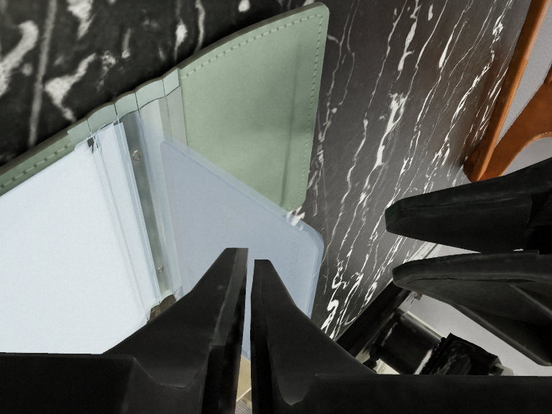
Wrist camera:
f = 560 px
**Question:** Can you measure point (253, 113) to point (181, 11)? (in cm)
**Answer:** Around 5.3 centimeters

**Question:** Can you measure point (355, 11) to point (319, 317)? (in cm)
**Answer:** Around 30.1 centimeters

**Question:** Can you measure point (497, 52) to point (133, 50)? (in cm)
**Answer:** Around 41.9 centimeters

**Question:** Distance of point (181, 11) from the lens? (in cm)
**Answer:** Around 15.2 centimeters

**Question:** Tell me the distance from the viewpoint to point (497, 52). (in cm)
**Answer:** Around 48.3 centimeters

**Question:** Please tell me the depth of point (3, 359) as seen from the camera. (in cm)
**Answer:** Around 3.4 centimeters

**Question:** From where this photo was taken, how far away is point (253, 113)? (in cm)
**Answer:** Around 19.7 centimeters

